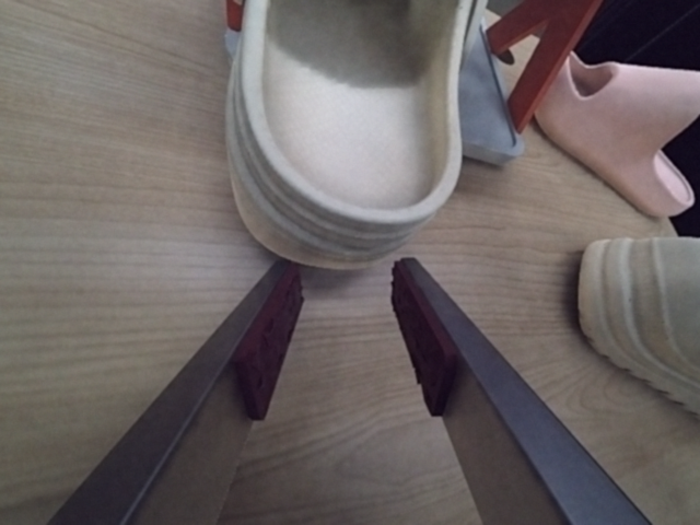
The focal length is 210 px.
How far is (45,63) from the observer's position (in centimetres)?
10.0

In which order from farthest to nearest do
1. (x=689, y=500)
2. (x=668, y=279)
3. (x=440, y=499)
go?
1. (x=689, y=500)
2. (x=668, y=279)
3. (x=440, y=499)

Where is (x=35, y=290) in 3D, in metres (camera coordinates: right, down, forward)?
(-0.117, 0.010, 0.078)

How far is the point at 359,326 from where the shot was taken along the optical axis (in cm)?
11.2

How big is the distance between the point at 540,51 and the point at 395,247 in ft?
0.814

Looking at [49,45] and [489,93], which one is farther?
[489,93]

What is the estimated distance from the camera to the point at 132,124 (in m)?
0.105

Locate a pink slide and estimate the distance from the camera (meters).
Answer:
[640, 119], 0.203 meters

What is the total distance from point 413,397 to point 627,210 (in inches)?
14.35

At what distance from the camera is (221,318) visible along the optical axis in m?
0.094

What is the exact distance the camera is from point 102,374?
77 mm

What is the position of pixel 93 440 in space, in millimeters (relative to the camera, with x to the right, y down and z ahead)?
(-88, 61, 72)

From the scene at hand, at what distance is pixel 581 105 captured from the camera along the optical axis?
21.0 cm

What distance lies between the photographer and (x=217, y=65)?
13.0 centimetres

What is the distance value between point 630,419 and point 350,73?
0.302 meters

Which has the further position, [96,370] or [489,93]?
[489,93]

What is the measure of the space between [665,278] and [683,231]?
1.280m

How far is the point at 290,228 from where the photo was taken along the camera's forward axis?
2.54 inches
